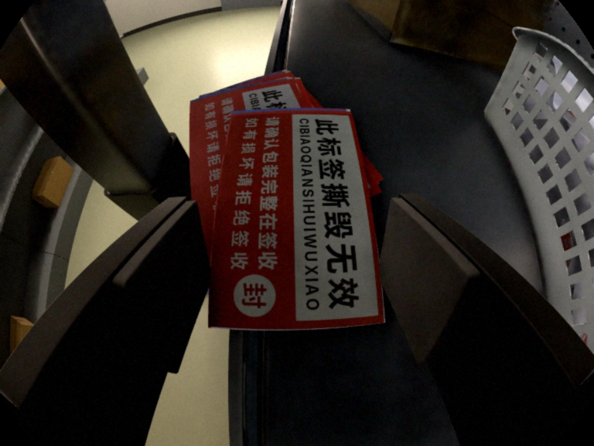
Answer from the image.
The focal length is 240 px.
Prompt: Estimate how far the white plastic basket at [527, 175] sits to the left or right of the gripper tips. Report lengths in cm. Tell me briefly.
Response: 12.9 centimetres right.

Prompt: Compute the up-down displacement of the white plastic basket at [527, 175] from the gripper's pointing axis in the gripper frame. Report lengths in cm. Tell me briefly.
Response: Looks like 2.1 centimetres up.

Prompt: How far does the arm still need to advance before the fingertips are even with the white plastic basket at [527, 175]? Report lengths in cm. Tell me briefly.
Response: Approx. 2.6 centimetres.

